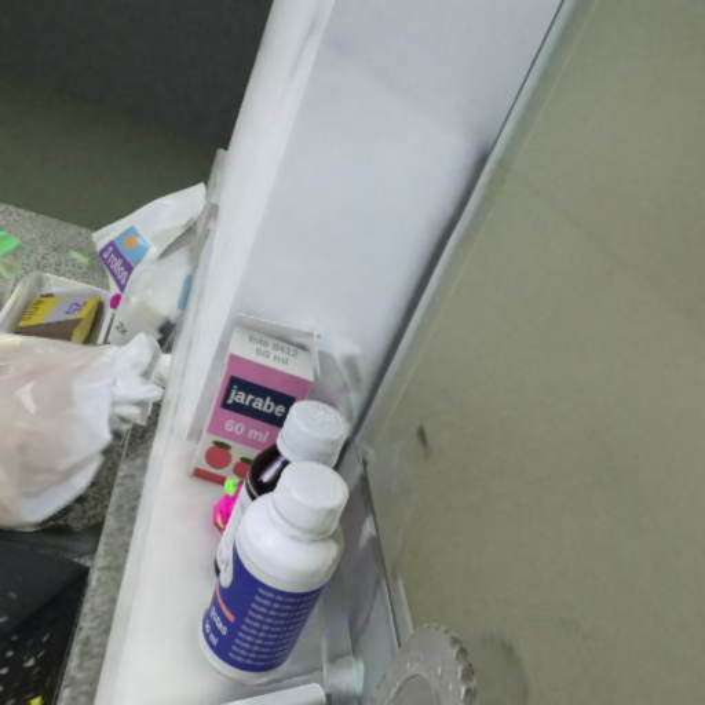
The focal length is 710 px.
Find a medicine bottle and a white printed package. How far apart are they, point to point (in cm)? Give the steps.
Medicine bottle: at (247, 638), depth ≈ 32.8 cm
White printed package: at (163, 254), depth ≈ 77.7 cm
Gap in the image plane ≈ 28.8 cm
Depth gap = 77.7 - 32.8 = 44.9 cm
Total distance = sqrt(gap in the image plane^2 + depth gap^2) = sqrt(28.8^2 + 44.9^2) = 53.3 cm
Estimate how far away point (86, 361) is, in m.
0.602
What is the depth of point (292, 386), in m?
0.420
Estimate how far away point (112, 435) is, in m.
0.596
